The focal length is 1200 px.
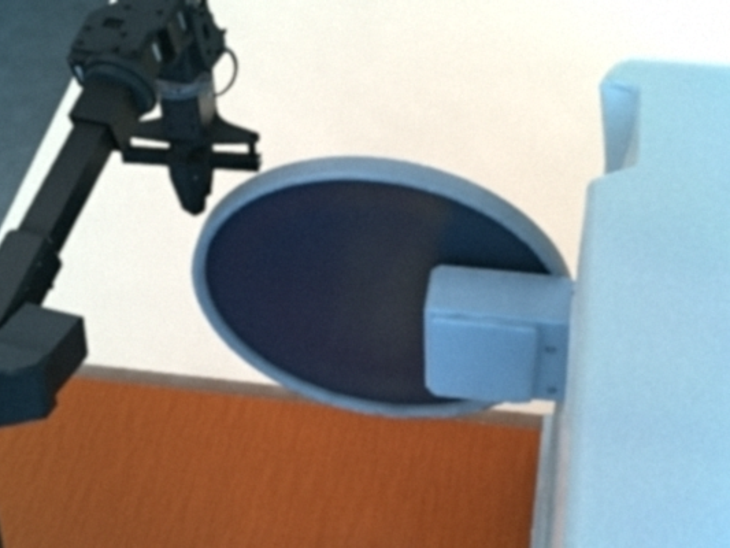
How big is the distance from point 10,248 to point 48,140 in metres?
0.706

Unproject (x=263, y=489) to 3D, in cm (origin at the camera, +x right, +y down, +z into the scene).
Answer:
(-8.6, 18.3, 101.6)

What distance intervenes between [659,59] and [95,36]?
0.335m

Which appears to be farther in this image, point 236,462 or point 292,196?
point 236,462

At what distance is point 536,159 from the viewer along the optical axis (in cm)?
127.1

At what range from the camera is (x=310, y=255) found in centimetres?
84.5

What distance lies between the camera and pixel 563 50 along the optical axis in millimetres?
1383

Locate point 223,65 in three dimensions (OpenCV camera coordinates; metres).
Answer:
(-0.165, -0.244, 1.396)

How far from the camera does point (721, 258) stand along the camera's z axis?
0.565 m

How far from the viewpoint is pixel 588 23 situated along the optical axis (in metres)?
1.411

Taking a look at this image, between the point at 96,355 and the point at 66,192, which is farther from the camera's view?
the point at 96,355

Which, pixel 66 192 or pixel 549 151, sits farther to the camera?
pixel 549 151

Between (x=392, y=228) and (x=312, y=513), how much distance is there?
0.306 m

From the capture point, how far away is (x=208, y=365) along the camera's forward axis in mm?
1118

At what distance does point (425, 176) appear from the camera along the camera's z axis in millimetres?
757

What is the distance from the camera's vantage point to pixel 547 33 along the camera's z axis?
140.3 centimetres

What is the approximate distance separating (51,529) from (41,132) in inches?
61.24
